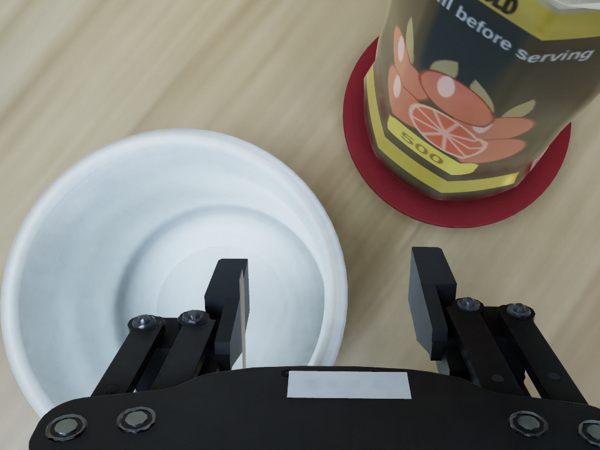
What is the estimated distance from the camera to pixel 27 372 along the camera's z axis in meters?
0.181

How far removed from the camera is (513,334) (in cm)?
13.7

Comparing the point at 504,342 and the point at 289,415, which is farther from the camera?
the point at 504,342

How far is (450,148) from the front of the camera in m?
0.217

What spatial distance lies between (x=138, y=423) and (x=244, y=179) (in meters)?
0.115

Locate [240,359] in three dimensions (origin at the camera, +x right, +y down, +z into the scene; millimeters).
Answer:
(-22, 50, 266)

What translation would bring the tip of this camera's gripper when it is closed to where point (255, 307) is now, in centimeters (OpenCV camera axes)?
(-2.4, 1.7, 9.4)

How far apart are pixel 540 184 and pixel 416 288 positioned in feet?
0.444

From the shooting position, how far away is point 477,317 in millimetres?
142

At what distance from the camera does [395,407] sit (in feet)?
0.365

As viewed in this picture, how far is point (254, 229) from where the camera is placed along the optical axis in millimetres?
274

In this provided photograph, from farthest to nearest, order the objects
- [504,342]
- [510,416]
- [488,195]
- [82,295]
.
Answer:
[488,195], [82,295], [504,342], [510,416]

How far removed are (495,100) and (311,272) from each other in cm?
11.7

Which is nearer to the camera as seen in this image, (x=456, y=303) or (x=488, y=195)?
(x=456, y=303)

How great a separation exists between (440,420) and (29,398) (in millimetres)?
115

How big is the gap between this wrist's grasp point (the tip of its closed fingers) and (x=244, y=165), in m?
0.043

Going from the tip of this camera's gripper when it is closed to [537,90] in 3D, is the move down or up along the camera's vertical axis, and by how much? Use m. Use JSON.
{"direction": "up", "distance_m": 0.046}

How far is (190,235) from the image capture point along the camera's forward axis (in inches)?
10.80

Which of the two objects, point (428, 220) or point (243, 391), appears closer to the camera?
point (243, 391)

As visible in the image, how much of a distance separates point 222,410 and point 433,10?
10.0 cm

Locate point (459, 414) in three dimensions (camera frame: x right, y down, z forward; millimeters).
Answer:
(25, 30, 110)

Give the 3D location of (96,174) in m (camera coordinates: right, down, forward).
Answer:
(-0.055, -0.014, 0.193)

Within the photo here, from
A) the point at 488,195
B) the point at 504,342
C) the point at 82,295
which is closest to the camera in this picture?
the point at 504,342

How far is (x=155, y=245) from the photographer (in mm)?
274

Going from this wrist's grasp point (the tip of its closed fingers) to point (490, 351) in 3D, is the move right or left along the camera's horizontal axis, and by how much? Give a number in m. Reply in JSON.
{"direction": "right", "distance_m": 0.029}

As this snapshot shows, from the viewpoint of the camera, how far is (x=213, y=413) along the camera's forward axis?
0.110 m
